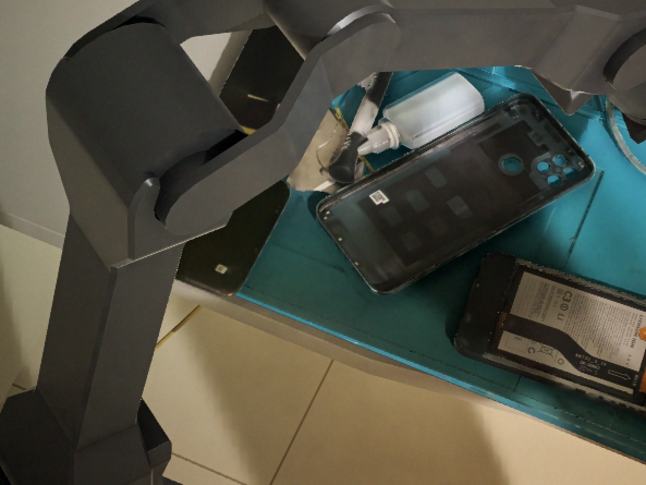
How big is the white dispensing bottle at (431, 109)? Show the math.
True size ≈ 6.0 cm
Edge pixels: (396, 129), (474, 87)
Size in the image = √((474 − 396)² + (129 − 87)²) = 89 px
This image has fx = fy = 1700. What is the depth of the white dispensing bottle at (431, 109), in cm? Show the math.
Distance = focal length × true size ÷ size in the image = 1700 × 6.0 ÷ 89 = 114.6 cm
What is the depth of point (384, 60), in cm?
68.0
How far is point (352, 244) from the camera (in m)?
1.05
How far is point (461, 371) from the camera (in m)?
1.01
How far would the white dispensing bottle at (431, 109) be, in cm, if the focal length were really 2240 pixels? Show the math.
Distance = focal length × true size ÷ size in the image = 2240 × 6.0 ÷ 89 = 151.0 cm
